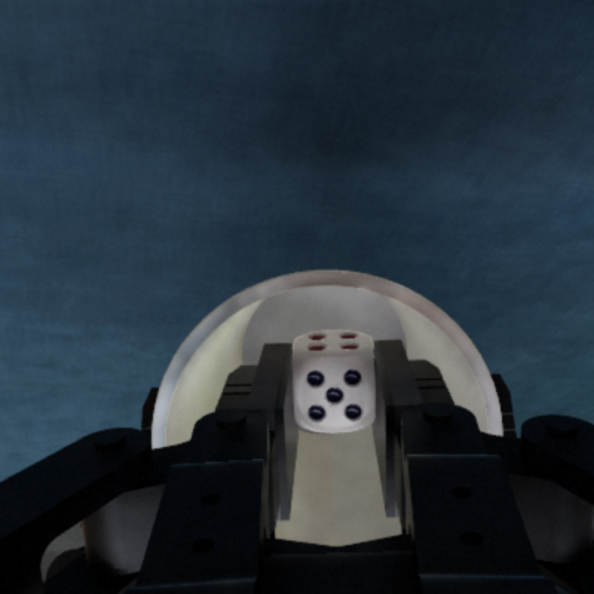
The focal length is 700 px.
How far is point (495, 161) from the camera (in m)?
0.223
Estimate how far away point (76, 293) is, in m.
0.283
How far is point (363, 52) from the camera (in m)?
0.185
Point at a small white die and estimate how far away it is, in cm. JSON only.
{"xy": [331, 364], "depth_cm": 14.3}
